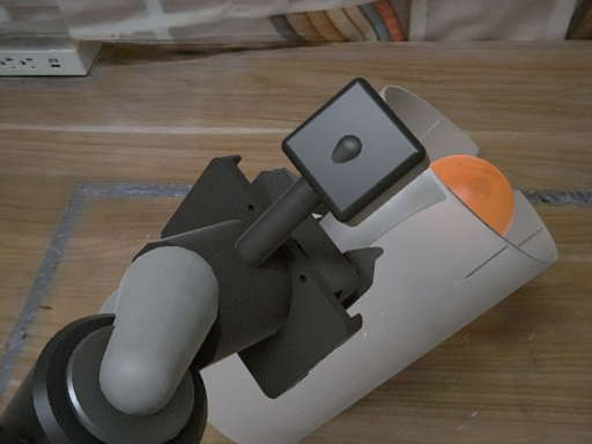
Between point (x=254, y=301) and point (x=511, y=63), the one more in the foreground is point (x=254, y=301).
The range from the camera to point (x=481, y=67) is 82.5 cm.
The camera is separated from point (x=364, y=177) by 23.8 cm.
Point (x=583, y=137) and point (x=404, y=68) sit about 23.6 cm from each other.
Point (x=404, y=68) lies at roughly 83.9 cm from the camera.
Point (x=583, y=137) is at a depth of 73.6 cm.
